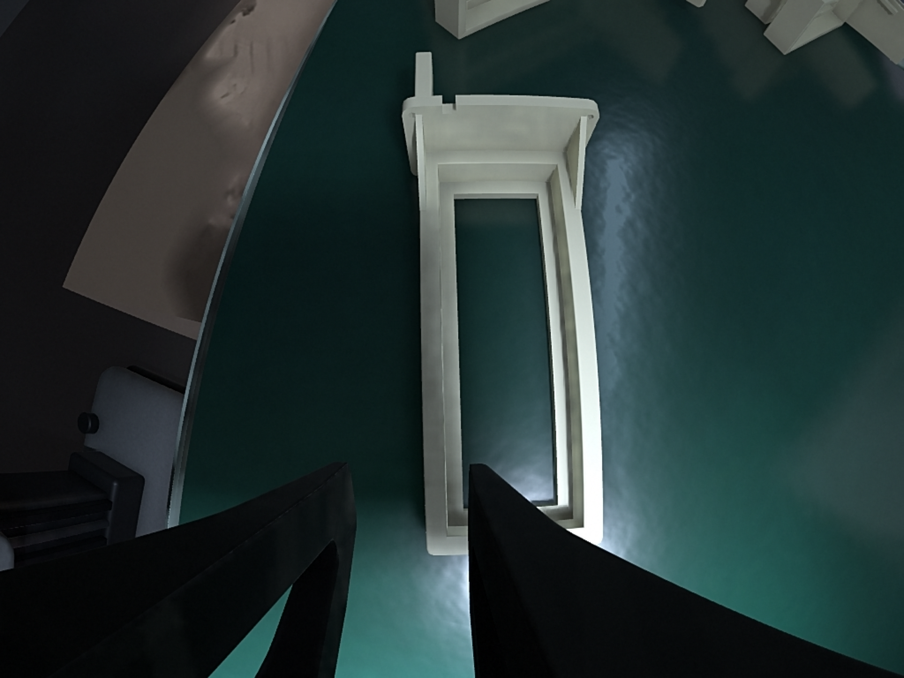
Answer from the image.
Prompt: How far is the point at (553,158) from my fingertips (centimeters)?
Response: 11.8 cm.

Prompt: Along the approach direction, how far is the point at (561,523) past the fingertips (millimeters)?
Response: 41 mm.

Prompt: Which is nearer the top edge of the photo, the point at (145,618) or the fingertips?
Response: The fingertips.

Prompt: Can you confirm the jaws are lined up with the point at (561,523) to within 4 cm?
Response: No.

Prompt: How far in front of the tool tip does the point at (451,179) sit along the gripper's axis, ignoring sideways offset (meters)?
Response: 0.097 m.

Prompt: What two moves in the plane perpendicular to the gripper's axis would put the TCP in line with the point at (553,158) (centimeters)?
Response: Right: 4.2 cm; up: 6.5 cm.

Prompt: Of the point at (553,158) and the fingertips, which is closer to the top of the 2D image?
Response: The point at (553,158).

